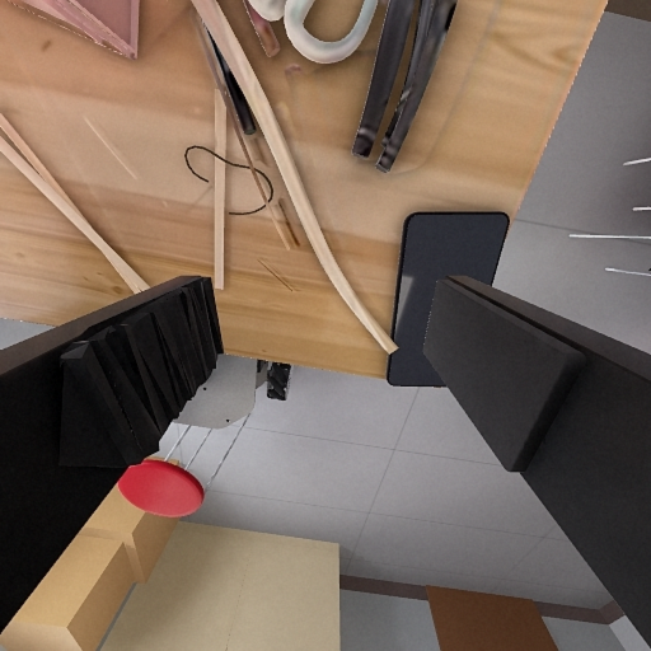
Operator: Distance from the end of the fingers to the long bamboo strip at pixel (x=232, y=52), please. (Unit: mm) Leave out the unit.
Robot: 179
Operator: What is the depth gap between the gripper fingertips and the pale bamboo strip at pixel (x=38, y=182), along the approach direction only? (Unit: mm) Leave out the unit.
Robot: 130
Operator: How would the gripper need to translate, in its own coordinates, for its tips to touch the bamboo strip at pixel (x=219, y=248)? (Unit: mm) Leave out the unit. Count right and up and forward as positive.
Robot: [-86, +6, +129]
Operator: By how much should the gripper move forward to bring its tips level with the thin black pen at pixel (x=237, y=90)? (Unit: mm) Leave out the unit.
Robot: 124
Operator: Which is in closer range of the fingertips, point (x=413, y=384) or point (x=215, y=249)?
Robot: point (x=215, y=249)
Operator: Relative to the hand, does the thin black pen at pixel (x=237, y=90) fall on the left or right?
Robot: left
